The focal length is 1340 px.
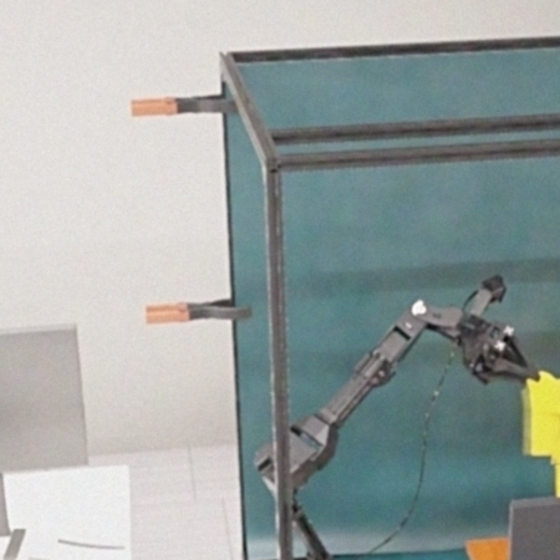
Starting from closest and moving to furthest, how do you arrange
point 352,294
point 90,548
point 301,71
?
point 301,71, point 352,294, point 90,548

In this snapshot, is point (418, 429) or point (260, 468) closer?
point (260, 468)

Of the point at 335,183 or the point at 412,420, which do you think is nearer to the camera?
the point at 335,183

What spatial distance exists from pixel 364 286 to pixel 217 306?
0.281 meters

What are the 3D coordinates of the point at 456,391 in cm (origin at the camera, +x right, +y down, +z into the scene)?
(34.7, 21.9, 262.4)

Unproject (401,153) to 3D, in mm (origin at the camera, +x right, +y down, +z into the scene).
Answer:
(152, -158, 1670)

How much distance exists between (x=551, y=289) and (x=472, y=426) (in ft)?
1.044

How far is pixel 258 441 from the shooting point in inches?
102.71

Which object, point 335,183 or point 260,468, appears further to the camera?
point 335,183

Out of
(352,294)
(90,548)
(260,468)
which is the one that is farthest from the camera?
(90,548)

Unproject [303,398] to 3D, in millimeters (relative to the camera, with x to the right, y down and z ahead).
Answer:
(45, 231, 2590)

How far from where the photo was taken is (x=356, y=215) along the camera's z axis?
2479mm

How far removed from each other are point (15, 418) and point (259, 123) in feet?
3.722

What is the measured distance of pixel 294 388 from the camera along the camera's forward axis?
258.1 cm

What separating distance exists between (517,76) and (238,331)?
0.699 metres

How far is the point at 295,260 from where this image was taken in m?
2.494

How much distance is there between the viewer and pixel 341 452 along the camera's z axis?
2639 mm

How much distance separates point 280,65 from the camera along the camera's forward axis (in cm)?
237.0

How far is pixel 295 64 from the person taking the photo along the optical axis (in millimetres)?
2372

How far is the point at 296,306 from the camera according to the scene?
99.41 inches

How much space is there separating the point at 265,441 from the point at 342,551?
0.925 feet

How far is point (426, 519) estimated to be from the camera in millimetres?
2702

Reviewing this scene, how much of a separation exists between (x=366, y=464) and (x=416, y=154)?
1.113 m
